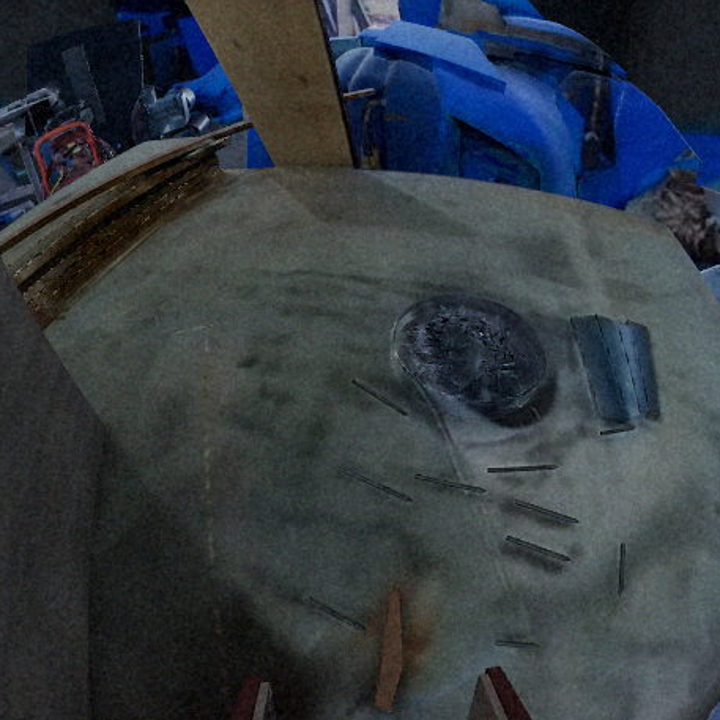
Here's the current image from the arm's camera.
| pixel [421, 445] camera depth | 27.8 cm. |
| lens-to-long brown wood strip seen at [71, 204] distance | 43.6 cm. |
| distance between the small silvery ridged strips seen at [624, 356] and the small brown tapered block seen at [391, 667] | 30.8 cm. |
| the plywood board seen at [278, 68] vs the small silvery ridged strips seen at [624, 356] closest | The small silvery ridged strips. |
